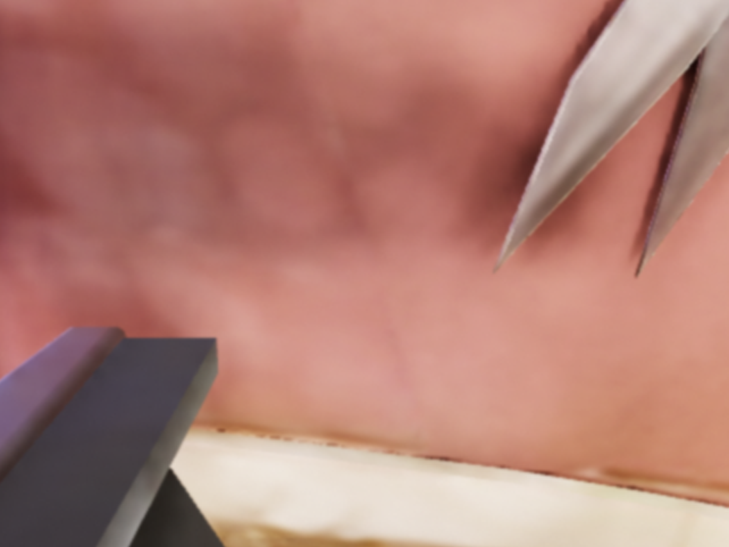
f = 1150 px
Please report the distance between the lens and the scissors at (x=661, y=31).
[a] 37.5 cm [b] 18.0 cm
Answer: [b]
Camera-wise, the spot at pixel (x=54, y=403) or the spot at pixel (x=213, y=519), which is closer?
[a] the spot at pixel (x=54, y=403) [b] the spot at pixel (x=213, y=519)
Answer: [a]
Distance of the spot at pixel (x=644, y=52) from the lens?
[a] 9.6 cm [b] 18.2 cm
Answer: [b]
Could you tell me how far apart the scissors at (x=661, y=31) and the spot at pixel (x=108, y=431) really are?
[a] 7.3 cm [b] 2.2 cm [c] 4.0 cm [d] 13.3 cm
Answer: [d]
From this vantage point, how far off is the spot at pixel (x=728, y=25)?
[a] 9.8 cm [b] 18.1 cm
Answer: [b]
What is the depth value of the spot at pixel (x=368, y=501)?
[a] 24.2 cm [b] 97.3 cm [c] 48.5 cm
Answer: [a]
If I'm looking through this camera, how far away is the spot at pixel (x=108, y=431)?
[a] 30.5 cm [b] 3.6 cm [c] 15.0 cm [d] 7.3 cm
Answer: [d]
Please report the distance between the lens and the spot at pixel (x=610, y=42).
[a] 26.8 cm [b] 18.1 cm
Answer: [b]
